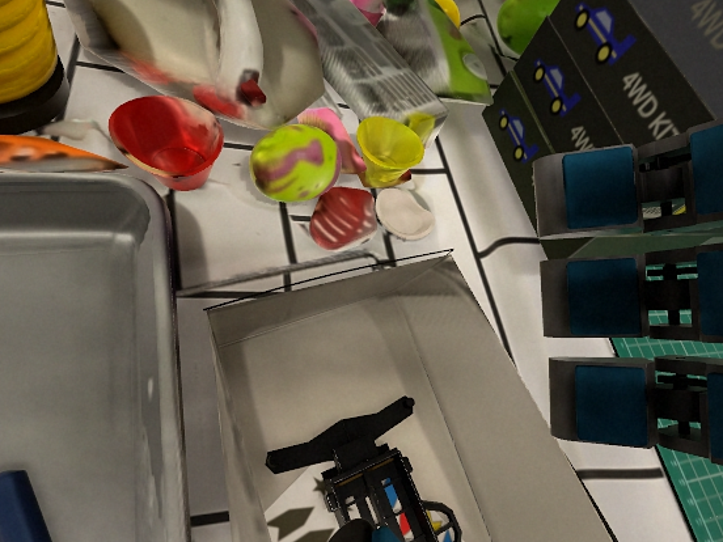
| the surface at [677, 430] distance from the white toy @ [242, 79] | 267 millimeters |
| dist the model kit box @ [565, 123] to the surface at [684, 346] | 169 millimeters |
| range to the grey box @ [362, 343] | 265 millimeters |
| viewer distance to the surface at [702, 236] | 296 millimeters |
